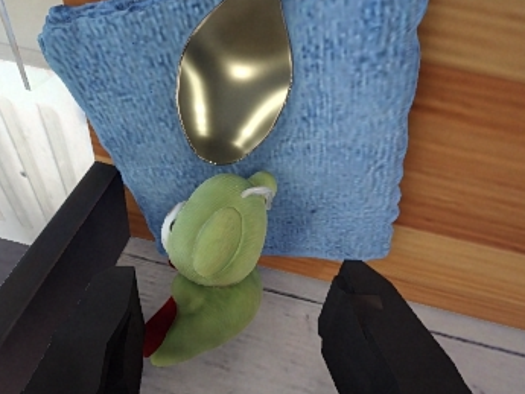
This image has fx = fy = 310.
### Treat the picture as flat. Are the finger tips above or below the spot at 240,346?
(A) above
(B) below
A

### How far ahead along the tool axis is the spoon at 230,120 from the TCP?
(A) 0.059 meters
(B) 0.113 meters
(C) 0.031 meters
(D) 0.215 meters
C

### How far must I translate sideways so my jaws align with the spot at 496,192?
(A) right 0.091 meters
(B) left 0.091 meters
A

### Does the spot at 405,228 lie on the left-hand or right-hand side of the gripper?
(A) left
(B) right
B

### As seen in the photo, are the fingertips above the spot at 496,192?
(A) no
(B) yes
A

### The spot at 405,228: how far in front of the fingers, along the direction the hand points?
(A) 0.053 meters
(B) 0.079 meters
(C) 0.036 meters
C

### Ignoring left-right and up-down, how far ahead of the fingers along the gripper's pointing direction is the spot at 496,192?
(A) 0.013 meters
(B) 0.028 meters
B

